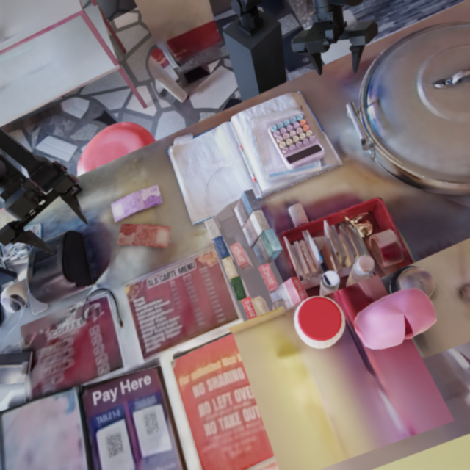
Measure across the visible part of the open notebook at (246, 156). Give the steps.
Real size: about 43.8 cm
Edges: (179, 184), (320, 126)
Size in pixels = sqrt((320 - 179)^2 + (184 - 126)^2) = 152 px
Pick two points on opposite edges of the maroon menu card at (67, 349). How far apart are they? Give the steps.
Real size: about 21.3 cm
Edges: (55, 312), (79, 384)
Size in pixels = sqrt((79 - 55)^2 + (384 - 312)^2) = 76 px
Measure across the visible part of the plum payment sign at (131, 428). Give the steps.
Real size: about 21.9 cm
Edges: (91, 439), (174, 417)
Size in pixels = sqrt((174 - 91)^2 + (439 - 417)^2) = 86 px
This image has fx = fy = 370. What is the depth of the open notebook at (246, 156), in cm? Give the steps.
Depth = focal length * real size / size in pixels = 370 * 43.8 / 152 = 106.6 cm
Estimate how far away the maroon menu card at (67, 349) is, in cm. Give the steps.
Depth = focal length * real size / size in pixels = 370 * 21.3 / 76 = 103.7 cm
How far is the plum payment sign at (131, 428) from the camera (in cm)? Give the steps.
Depth = focal length * real size / size in pixels = 370 * 21.9 / 86 = 94.2 cm
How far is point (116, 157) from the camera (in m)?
1.489
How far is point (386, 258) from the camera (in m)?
0.834
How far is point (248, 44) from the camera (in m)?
1.211
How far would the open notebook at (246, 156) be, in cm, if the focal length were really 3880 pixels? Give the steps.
Depth = focal length * real size / size in pixels = 3880 * 43.8 / 152 = 1118.1 cm
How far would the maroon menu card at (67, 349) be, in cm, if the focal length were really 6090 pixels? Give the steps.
Depth = focal length * real size / size in pixels = 6090 * 21.3 / 76 = 1706.8 cm
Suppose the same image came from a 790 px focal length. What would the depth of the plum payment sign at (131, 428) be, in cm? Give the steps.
Depth = focal length * real size / size in pixels = 790 * 21.9 / 86 = 201.2 cm
